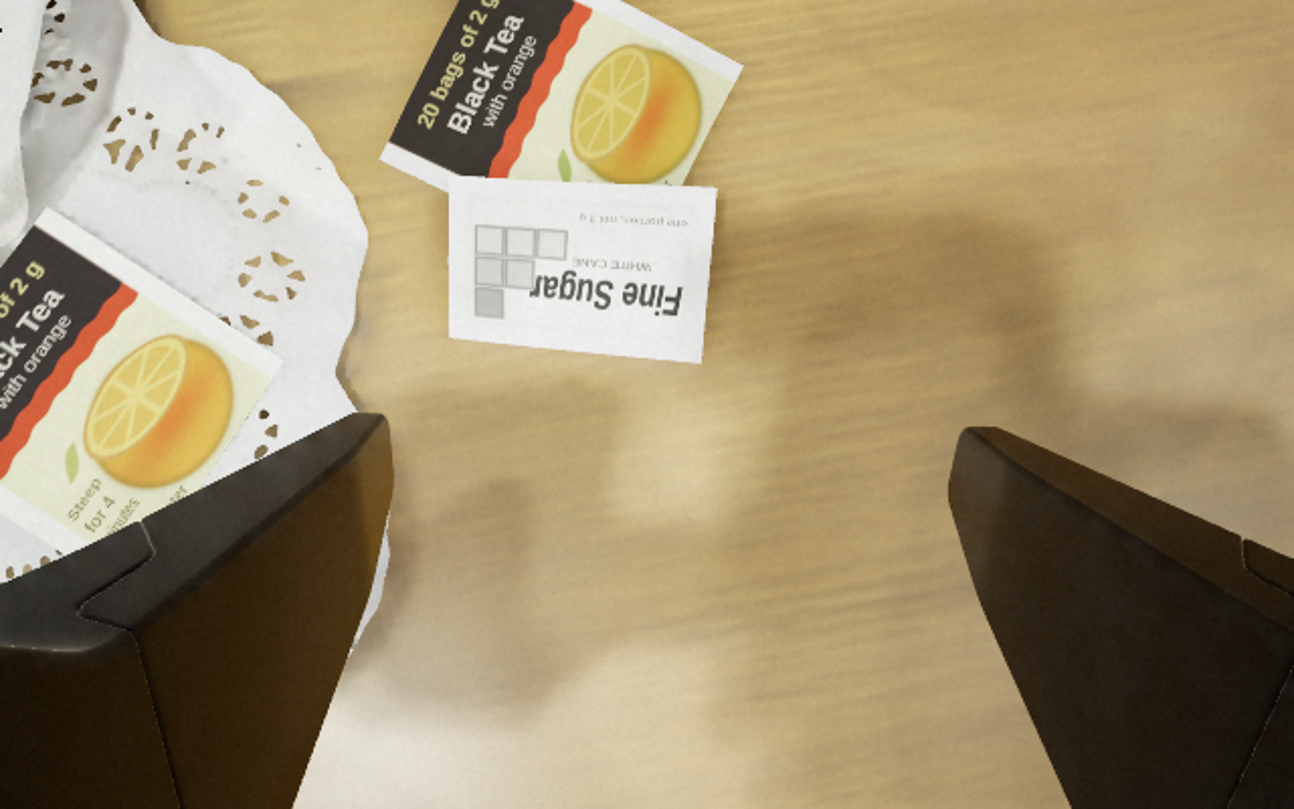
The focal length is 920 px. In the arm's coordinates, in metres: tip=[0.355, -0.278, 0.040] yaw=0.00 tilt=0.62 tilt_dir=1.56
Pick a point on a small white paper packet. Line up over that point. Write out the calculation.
Small white paper packet: at (561, 288)
Going straight down, the gripper lands at: (639, 497)
Error right in the picture ≈ -0.018 m
Error up in the picture ≈ 0.044 m
Picture right, in the arm's axes = (cos(yaw), sin(yaw)) = (cos(0.00), sin(0.00)) = (1.000, 0.000)
Picture up, in the arm's axes = (-sin(yaw), cos(yaw)) = (0.000, 1.000)
Move = error right × picture right + error up × picture up = -0.018 × (1.000, 0.000) + 0.044 × (0.000, 1.000) = (-0.018, 0.044) m
Target = tip + move = (0.355, -0.278) + (-0.018, 0.044) = (0.337, -0.234) m
Distance to move = √((-0.018)² + 0.044²) = 0.048 m
Lined up before the move (within 0.02 m)? 0.048 ≥ 0.02, so no
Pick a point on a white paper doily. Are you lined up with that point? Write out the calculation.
White paper doily: at (203, 267)
Going straight down, the gripper lands at: (639, 497)
Error right in the picture ≈ -0.094 m
Error up in the picture ≈ 0.047 m
Picture right, in the arm's axes = (cos(yaw), sin(yaw)) = (cos(0.00), sin(0.00)) = (1.000, 0.000)
Picture up, in the arm's axes = (-sin(yaw), cos(yaw)) = (0.000, 1.000)
Move = error right × picture right + error up × picture up = -0.094 × (1.000, 0.000) + 0.047 × (0.000, 1.000) = (-0.094, 0.047) m
Target = tip + move = (0.355, -0.278) + (-0.094, 0.047) = (0.261, -0.231) m
Distance to move = √((-0.094)² + 0.047²) = 0.105 m
Lined up (within 0.02 m)? 0.105 ≥ 0.02, so no
